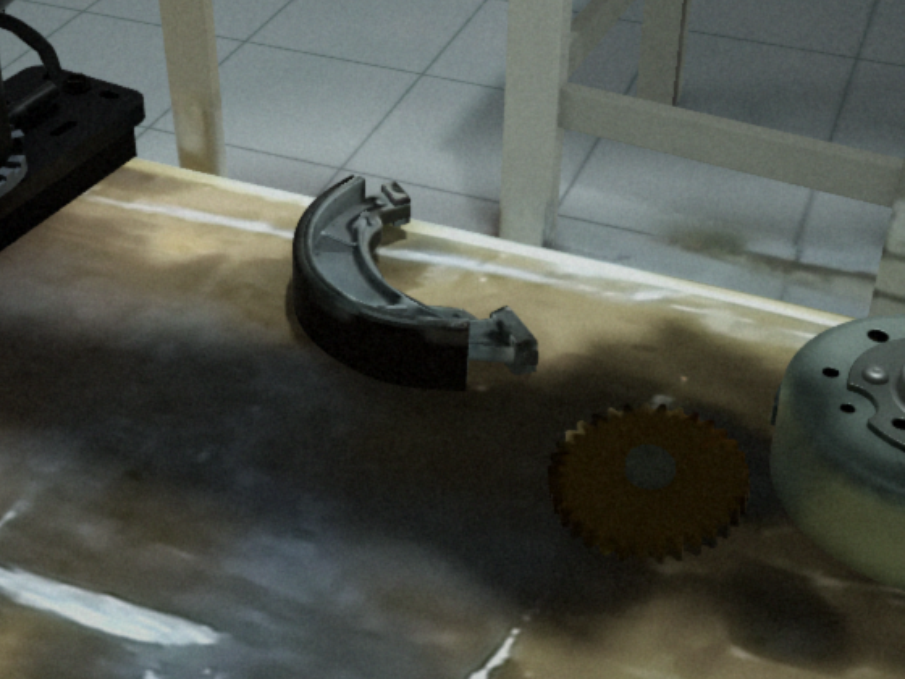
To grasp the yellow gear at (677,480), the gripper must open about 6 cm.
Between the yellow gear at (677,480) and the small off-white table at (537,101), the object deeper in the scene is the small off-white table.
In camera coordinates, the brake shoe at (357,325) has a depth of 55 cm.
